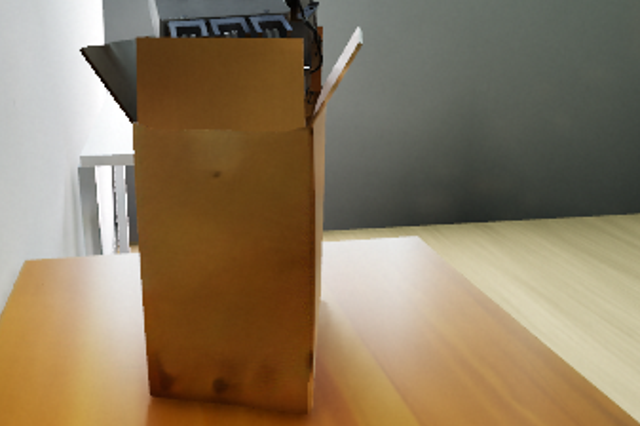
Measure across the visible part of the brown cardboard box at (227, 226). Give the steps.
Actual span: about 27.2 cm
Opposite edges: (220, 38), (234, 404)
Span in the image = sqrt((234 - 220)^2 + (404 - 38)^2) = 366 px
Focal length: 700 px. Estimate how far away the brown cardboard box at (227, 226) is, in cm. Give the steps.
Depth = focal length * actual span / span in the image = 700 * 27.2 / 366 = 52.0 cm
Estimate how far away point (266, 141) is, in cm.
47.1
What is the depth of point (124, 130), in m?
1.707
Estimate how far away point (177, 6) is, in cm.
53.3
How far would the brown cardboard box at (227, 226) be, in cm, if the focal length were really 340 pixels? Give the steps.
Depth = focal length * actual span / span in the image = 340 * 27.2 / 366 = 25.3 cm
